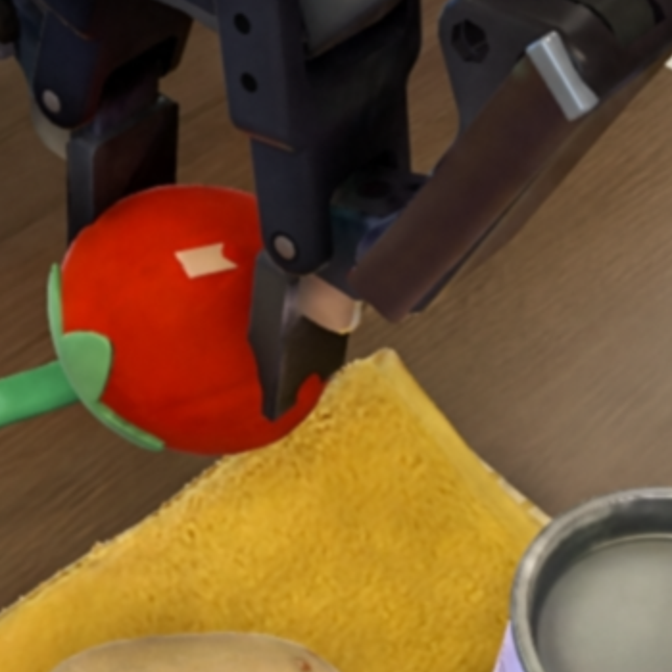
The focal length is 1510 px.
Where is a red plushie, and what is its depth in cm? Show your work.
Position in the image: (171, 248)
Edge pixels: (107, 211), (122, 437)
Span in pixels = √((122 − 107)² + (437 − 211)²) = 226 px
Real span ≈ 4.1 cm
Distance = focal length × real span ÷ span in pixels = 1510 × 4.1 ÷ 226 = 27.4 cm
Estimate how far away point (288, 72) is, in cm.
21.2
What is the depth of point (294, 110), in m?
0.22
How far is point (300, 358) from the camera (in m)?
0.26
